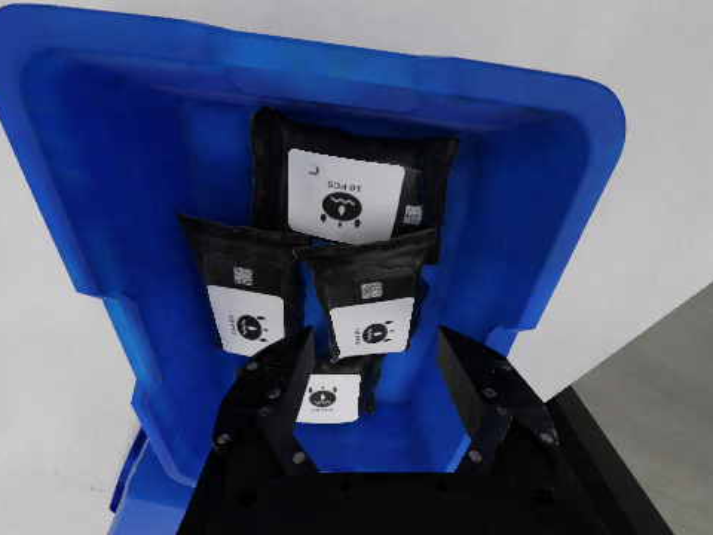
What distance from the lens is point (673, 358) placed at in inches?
51.83

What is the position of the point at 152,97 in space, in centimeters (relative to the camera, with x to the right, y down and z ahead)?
(-10.5, -8.8, 15.2)

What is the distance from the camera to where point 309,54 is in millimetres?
106

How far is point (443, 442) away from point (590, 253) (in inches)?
7.55

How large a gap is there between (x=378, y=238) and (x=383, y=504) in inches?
5.44

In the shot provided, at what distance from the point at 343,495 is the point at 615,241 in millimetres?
257

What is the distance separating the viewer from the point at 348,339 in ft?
0.667

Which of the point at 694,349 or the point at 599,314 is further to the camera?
the point at 694,349

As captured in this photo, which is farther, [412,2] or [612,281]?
[612,281]

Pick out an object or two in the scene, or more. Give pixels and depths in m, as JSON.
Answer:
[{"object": "black package", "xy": [357, 292], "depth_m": 0.177}]

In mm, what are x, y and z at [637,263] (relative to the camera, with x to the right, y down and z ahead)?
(222, -3, 222)

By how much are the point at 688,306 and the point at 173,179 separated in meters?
1.801

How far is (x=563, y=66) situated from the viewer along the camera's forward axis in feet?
0.524

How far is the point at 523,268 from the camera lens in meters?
0.149

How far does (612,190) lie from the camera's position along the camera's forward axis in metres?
0.194

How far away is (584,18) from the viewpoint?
14.9 centimetres

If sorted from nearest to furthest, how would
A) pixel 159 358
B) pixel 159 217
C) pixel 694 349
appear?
pixel 159 217 < pixel 159 358 < pixel 694 349

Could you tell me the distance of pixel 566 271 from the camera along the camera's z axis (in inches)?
8.93
